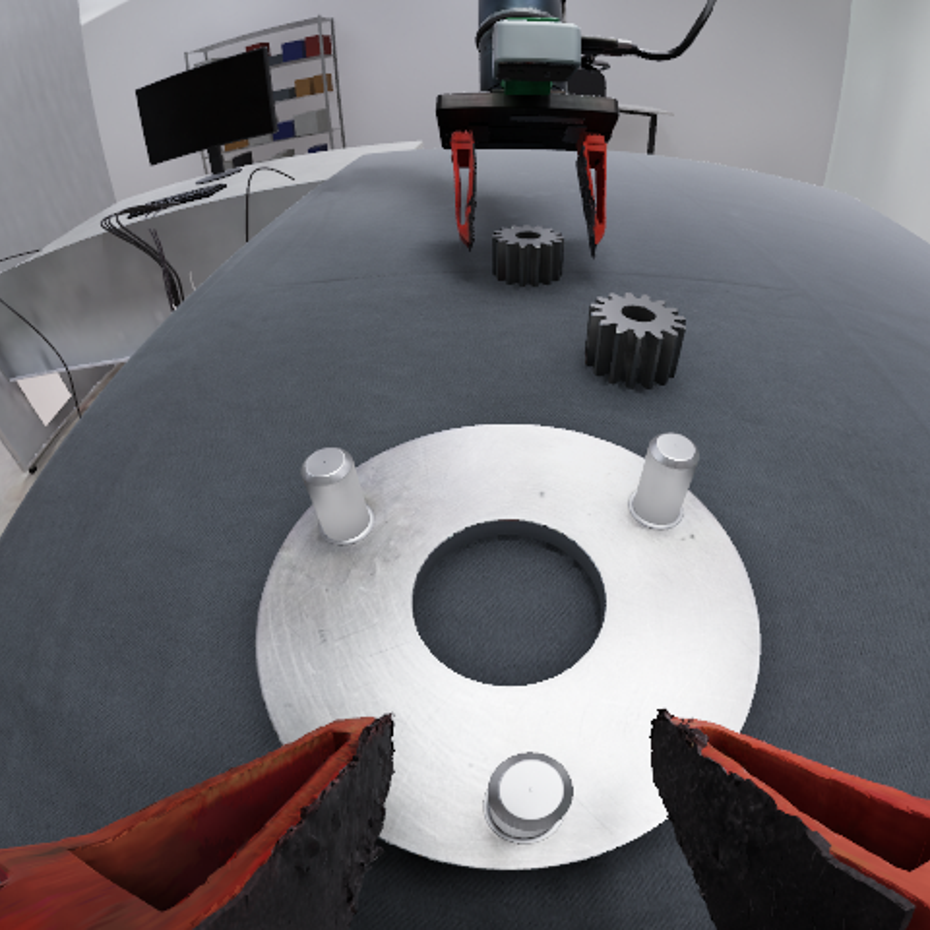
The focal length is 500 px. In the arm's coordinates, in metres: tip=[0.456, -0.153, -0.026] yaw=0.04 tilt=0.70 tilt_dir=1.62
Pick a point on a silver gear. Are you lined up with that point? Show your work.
Silver gear: at (524, 250)
Spot straight below the gripper: (519, 784)
Error right in the image ≈ 0.011 m
Error up in the image ≈ 0.251 m
Image right, in the arm's axes = (cos(yaw), sin(yaw)) = (cos(0.04), sin(0.04)) = (0.999, 0.040)
Image up, in the arm's axes = (-sin(yaw), cos(yaw)) = (-0.040, 0.999)
Move = error right × image right + error up × image up = 0.011 × (0.999, 0.040) + 0.251 × (-0.040, 0.999) = (0.001, 0.251) m
New position = tip + move = (0.456, -0.153) + (0.001, 0.251) = (0.457, 0.098) m
Distance to move = √(0.001² + 0.251²) = 0.251 m
Lined up (within 0.02 m)? 0.251 ≥ 0.02, so no
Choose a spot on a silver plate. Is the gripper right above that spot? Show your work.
Silver plate: at (372, 562)
Spot straight below the gripper: (519, 784)
Error right in the image ≈ -0.039 m
Error up in the image ≈ 0.059 m
Image right, in the arm's axes = (cos(yaw), sin(yaw)) = (cos(0.04), sin(0.04)) = (0.999, 0.040)
Image up, in the arm's axes = (-sin(yaw), cos(yaw)) = (-0.040, 0.999)
Move = error right × image right + error up × image up = -0.039 × (0.999, 0.040) + 0.059 × (-0.040, 0.999) = (-0.041, 0.057) m
New position = tip + move = (0.456, -0.153) + (-0.041, 0.057) = (0.415, -0.096) m
Distance to move = √((-0.041)² + 0.057²) = 0.070 m
Lined up (within 0.02 m)? 0.070 ≥ 0.02, so no
